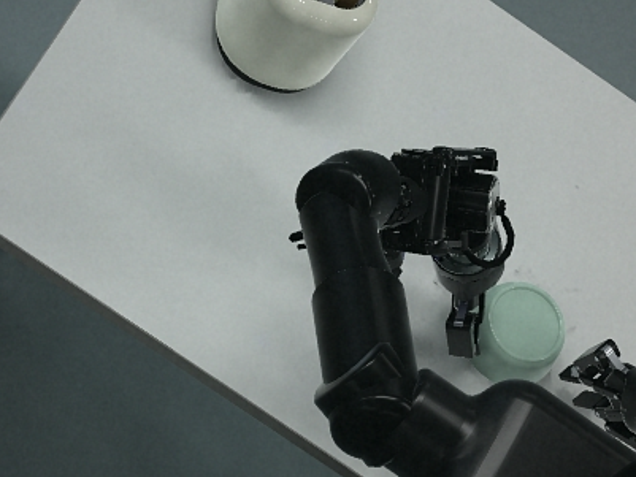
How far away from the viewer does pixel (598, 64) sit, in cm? 567
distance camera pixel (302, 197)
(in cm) 410
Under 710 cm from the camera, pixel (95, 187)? yes
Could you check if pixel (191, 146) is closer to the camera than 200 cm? no
